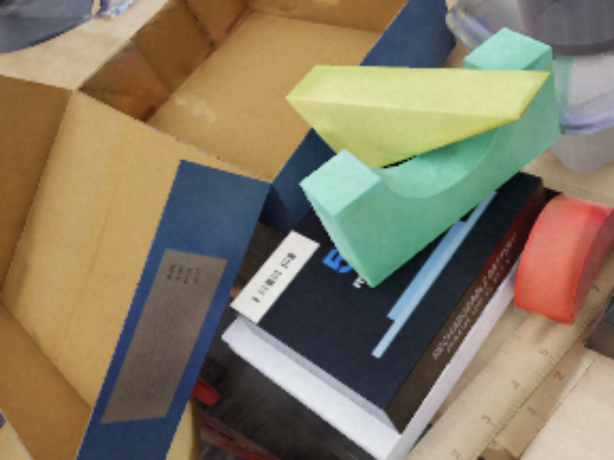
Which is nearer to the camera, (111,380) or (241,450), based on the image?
(111,380)

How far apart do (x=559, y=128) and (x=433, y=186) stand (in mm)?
92

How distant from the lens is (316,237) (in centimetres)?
39.6

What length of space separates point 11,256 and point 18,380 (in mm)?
171

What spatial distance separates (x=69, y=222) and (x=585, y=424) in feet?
1.483

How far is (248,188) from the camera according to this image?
39.6cm

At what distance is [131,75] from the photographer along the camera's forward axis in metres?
0.636

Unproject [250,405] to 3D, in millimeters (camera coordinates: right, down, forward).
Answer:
(-143, 441, 1550)

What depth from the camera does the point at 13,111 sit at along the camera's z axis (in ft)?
1.889

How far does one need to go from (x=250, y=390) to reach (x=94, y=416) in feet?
4.083

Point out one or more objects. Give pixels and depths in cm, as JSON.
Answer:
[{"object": "open cardboard box", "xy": [111, 290], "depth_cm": 50.5}, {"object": "wooden ruler", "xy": [489, 405], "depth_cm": 34.4}]

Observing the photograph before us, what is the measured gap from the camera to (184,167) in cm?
35.8

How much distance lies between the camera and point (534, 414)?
1.106 ft

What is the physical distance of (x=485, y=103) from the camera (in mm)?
296

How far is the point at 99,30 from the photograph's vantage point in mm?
877

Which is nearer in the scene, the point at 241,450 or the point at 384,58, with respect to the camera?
the point at 384,58

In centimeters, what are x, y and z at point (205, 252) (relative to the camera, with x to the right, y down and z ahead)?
(-6.5, 1.4, 39.1)

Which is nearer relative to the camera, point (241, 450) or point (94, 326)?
point (94, 326)
